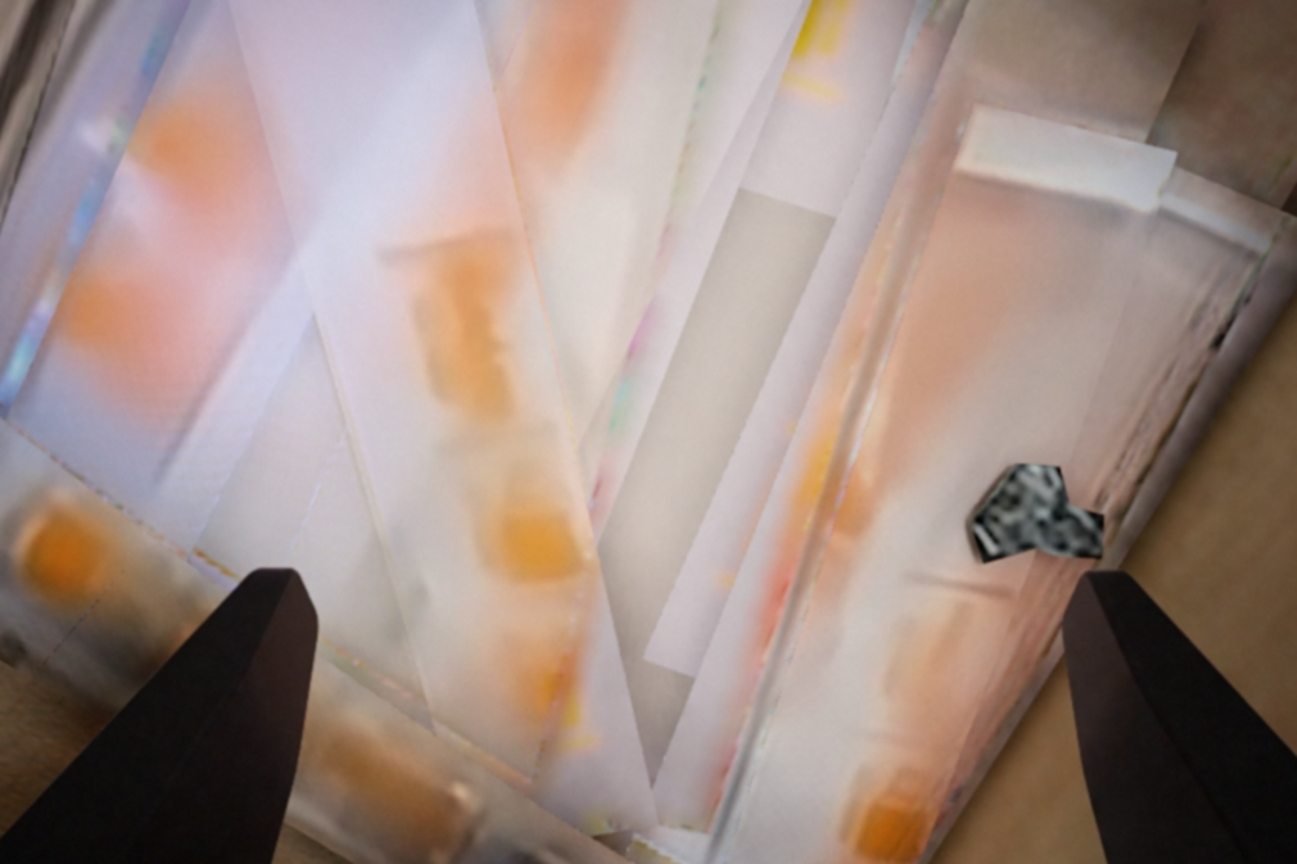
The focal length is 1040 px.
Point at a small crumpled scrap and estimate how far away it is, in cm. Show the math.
Pixel: (1030, 505)
Opposite edges: (975, 514), (1087, 510)
Size in pixels = sqrt((1087 - 975)**2 + (514 - 510)**2) = 112 px
Physical size ~ 2.6 cm
Depth = focal length * physical size / size in pixels = 1040 * 2.6 / 112 = 24.1 cm
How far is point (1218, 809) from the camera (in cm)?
8.0
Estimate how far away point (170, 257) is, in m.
0.208
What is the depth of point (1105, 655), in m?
0.098
